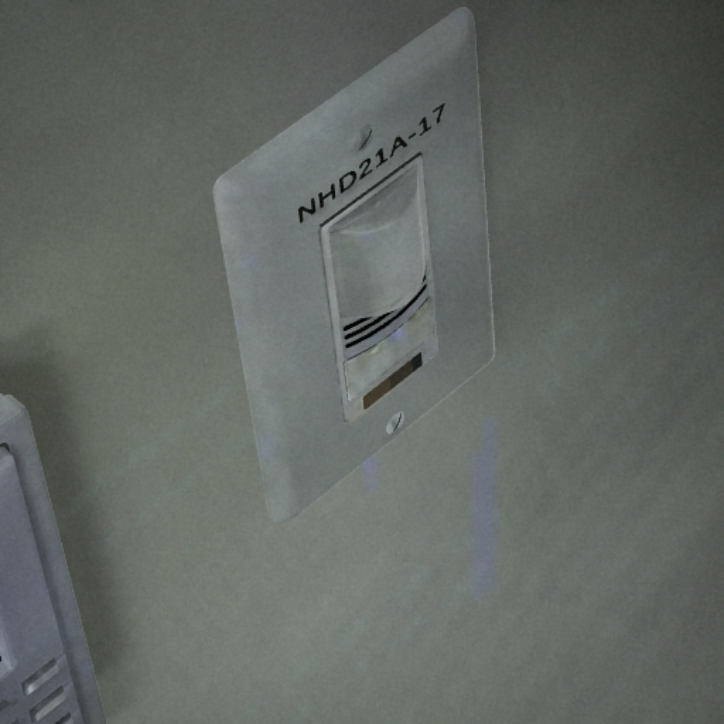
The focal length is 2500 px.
the light switch button at (357, 383) range from camera: 603 mm
the spot at pixel (222, 272) range from camera: 553 mm
the spot at pixel (365, 553) depth value: 661 mm
distance between the light switch button at (357, 383) and the spot at pixel (157, 648): 82 mm
straight-line distance the spot at pixel (297, 311) to the spot at pixel (222, 272): 26 mm
the spot at pixel (706, 433) depth value: 774 mm
the spot at pixel (436, 389) → the spot at pixel (706, 433) length: 167 mm
sensor-to-spot at pixel (157, 648) distance: 612 mm
